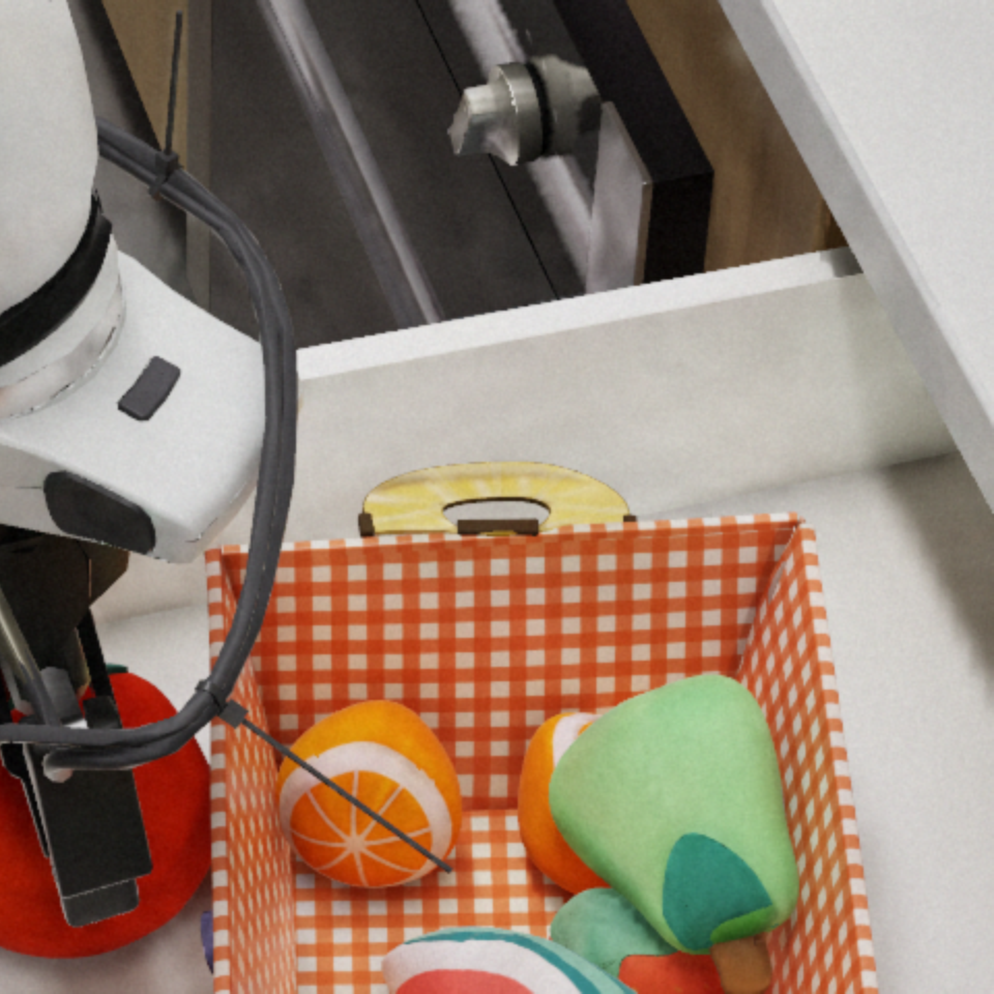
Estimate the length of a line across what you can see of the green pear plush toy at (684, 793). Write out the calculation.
Actual size ~ 7.7 cm
Opposite edges: (602, 716), (797, 900)
Size in pixels = sqrt((797 - 602)**2 + (900 - 716)**2) = 268 px
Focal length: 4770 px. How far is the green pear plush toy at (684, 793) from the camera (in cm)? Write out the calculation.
Depth = focal length * actual size / size in pixels = 4770 * 7.7 / 268 = 137.0 cm
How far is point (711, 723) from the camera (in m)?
1.36
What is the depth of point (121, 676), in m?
1.42
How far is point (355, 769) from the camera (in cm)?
141.0
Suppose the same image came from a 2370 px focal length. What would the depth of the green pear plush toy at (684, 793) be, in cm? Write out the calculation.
Depth = focal length * actual size / size in pixels = 2370 * 7.7 / 268 = 68.1 cm
